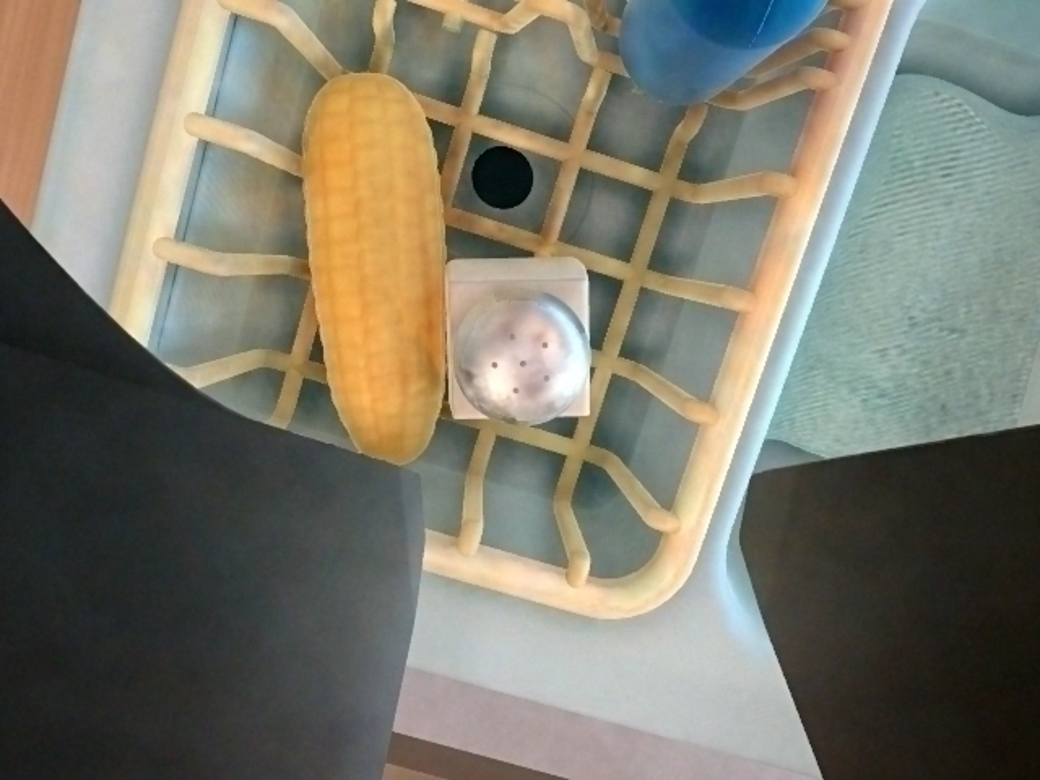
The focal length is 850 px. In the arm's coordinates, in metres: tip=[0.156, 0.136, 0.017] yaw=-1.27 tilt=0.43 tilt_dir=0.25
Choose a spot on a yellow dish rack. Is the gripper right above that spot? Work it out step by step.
Yellow dish rack: pixel (681, 541)
Where the gripper would land: (553, 414)
Gap right in the picture ≈ 0.028 m
Gap up in the picture ≈ -0.029 m
Picture right, in the arm's axes = (cos(yaw), sin(yaw)) = (cos(-1.27), sin(-1.27)) = (0.296, -0.955)
Picture up, in the arm's axes = (-sin(yaw), cos(yaw)) = (0.955, 0.296)
Move = gap right · picture right + gap up · picture up = 0.028 · (0.296, -0.955) + (-0.029) · (0.955, 0.296) = (-0.019, -0.035) m
New position = tip + move = (0.156, 0.136) + (-0.019, -0.035) = (0.137, 0.101) m
Distance to move = √((-0.019)² + (-0.035)²) = 0.040 m
Lined up (within 0.02 m)? 0.040 ≥ 0.02, so no
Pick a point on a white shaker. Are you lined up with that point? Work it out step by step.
White shaker: pixel (541, 348)
Where the gripper would land: (553, 414)
Gap right in the picture ≈ -0.003 m
Gap up in the picture ≈ 0.016 m
Picture right, in the arm's axes = (cos(yaw), sin(yaw)) = (cos(-1.27), sin(-1.27)) = (0.296, -0.955)
Picture up, in the arm's axes = (-sin(yaw), cos(yaw)) = (0.955, 0.296)
Move = gap right · picture right + gap up · picture up = -0.003 · (0.296, -0.955) + 0.016 · (0.955, 0.296) = (0.014, 0.008) m
New position = tip + move = (0.156, 0.136) + (0.014, 0.008) = (0.170, 0.144) m
Distance to move = √(0.014² + 0.008²) = 0.016 m
Lined up (within 0.02 m)? 0.016 < 0.02, so yes
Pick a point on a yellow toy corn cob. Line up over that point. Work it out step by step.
Yellow toy corn cob: pixel (389, 153)
Where the gripper would land: (553, 414)
Gap right in the picture ≈ -0.035 m
Gap up in the picture ≈ 0.055 m
Picture right, in the arm's axes = (cos(yaw), sin(yaw)) = (cos(-1.27), sin(-1.27)) = (0.296, -0.955)
Picture up, in the arm's axes = (-sin(yaw), cos(yaw)) = (0.955, 0.296)
Move = gap right · picture right + gap up · picture up = -0.035 · (0.296, -0.955) + 0.055 · (0.955, 0.296) = (0.042, 0.050) m
New position = tip + move = (0.156, 0.136) + (0.042, 0.050) = (0.198, 0.186) m
Distance to move = √(0.042² + 0.050²) = 0.065 m
Lined up to begin with (within 0.02 m)? 0.065 ≥ 0.02, so no
